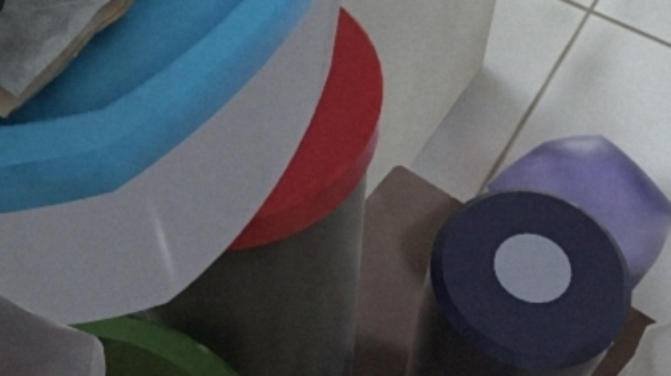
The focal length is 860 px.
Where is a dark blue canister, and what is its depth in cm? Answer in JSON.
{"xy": [478, 329], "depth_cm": 30.1}
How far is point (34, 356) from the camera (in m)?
0.119
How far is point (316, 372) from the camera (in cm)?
34.3
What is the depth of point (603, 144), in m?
0.478
